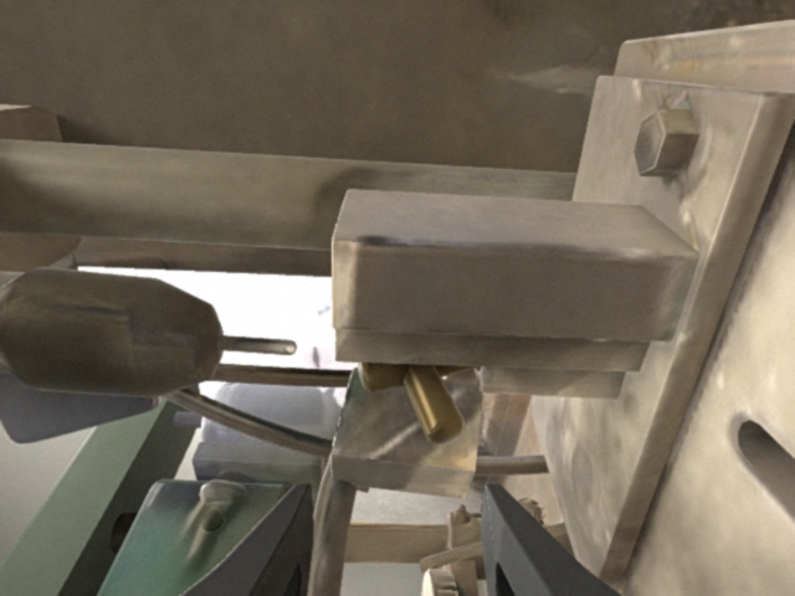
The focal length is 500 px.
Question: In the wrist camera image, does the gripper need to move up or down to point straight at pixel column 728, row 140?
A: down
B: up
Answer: B

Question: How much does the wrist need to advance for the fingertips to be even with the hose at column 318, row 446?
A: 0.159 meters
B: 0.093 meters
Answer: A

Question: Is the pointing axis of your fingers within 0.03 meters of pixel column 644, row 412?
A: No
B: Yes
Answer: A

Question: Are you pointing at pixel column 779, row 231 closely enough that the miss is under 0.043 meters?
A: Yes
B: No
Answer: B

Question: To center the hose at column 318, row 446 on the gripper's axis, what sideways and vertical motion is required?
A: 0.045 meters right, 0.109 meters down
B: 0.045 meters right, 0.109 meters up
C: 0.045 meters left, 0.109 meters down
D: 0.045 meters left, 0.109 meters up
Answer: C

